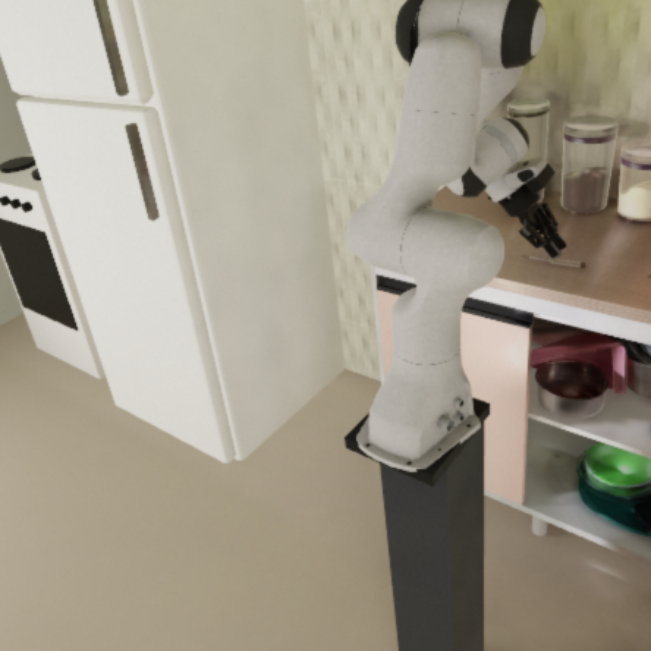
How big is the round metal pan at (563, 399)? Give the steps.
True size ≈ 16.8 cm
Opposite edges: (536, 388), (608, 388)
Apparent size = 608 − 536 = 72 px
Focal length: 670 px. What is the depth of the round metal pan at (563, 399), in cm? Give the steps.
Distance from the camera = focal length × true size / apparent size = 670 × 16.8 / 72 = 156.3 cm
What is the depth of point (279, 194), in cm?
211.2
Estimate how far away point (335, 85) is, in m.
2.117
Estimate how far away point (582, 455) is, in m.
1.824
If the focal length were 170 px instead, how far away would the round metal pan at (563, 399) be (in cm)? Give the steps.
Distance from the camera = focal length × true size / apparent size = 170 × 16.8 / 72 = 39.7 cm
